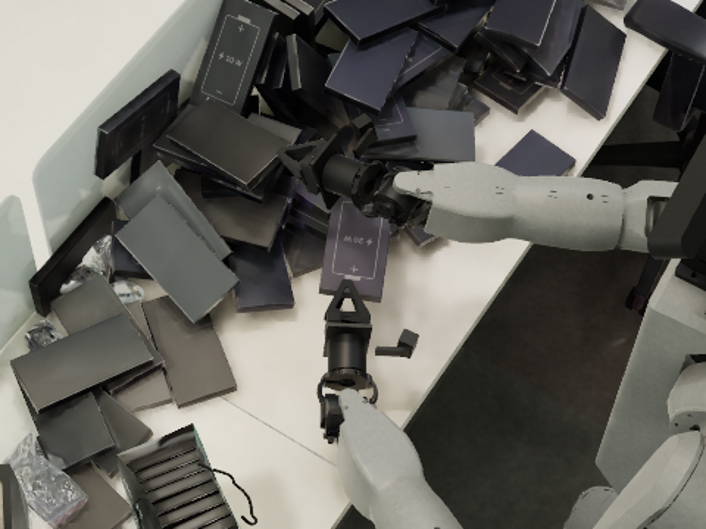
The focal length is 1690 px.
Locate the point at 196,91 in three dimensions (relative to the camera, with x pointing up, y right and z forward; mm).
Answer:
(275, -249, 2691)

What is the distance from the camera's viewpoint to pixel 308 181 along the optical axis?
2.502m

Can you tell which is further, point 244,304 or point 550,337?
point 550,337

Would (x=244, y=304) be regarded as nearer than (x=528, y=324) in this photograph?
Yes

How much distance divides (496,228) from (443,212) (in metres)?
0.083

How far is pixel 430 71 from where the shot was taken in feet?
9.190

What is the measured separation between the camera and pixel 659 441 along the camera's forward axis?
6.776ft

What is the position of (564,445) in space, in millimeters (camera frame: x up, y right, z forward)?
(-356, 414, 3317)

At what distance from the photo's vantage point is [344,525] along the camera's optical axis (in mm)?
3219

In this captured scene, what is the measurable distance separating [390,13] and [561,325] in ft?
3.161

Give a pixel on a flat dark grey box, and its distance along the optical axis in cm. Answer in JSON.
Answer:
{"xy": [83, 351], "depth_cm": 252.8}

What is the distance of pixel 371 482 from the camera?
2.292m

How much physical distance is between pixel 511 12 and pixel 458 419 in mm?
899

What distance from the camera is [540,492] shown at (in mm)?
3264

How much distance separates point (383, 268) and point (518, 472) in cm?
88.7

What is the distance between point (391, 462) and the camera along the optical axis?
2312 mm

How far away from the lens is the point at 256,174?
252.6 centimetres

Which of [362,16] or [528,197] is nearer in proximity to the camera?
[528,197]
